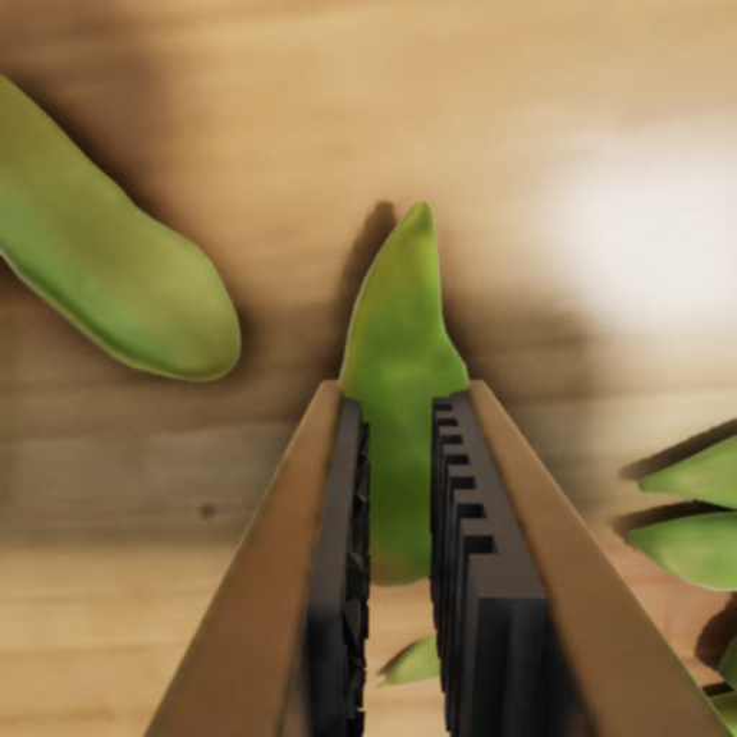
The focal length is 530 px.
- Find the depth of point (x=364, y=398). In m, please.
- 0.062 m
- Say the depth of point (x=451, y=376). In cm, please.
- 6.3 cm
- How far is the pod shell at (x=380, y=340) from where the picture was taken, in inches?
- 2.4 in
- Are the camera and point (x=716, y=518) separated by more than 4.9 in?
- nope
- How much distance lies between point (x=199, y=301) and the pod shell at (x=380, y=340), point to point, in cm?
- 2.3 cm
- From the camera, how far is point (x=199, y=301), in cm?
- 6.4 cm
